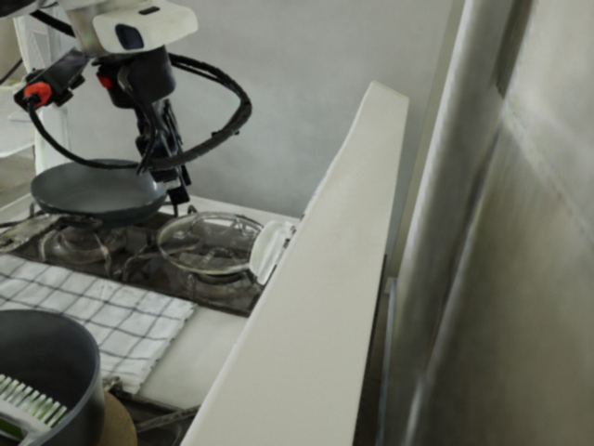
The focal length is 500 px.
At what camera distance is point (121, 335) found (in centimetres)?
59.0

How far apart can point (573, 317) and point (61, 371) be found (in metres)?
0.45

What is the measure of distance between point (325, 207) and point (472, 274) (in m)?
0.52

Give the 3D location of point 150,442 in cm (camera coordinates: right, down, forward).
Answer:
(-14.7, 22.1, 50.0)

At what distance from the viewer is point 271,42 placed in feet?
2.69

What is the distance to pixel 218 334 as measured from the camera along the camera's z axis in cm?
61.9

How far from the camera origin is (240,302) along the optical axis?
720 millimetres

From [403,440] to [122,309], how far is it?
0.80 metres

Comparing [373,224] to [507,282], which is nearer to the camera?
[373,224]

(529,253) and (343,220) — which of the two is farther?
(529,253)

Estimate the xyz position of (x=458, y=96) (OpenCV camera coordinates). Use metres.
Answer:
(0.461, -0.361, 1.412)

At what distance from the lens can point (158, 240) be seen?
27.93 inches

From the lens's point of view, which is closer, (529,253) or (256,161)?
(529,253)

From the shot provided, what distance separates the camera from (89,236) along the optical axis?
786 millimetres

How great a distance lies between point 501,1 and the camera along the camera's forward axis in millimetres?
1025

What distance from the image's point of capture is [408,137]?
83.2 centimetres

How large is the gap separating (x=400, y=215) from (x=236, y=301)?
349mm
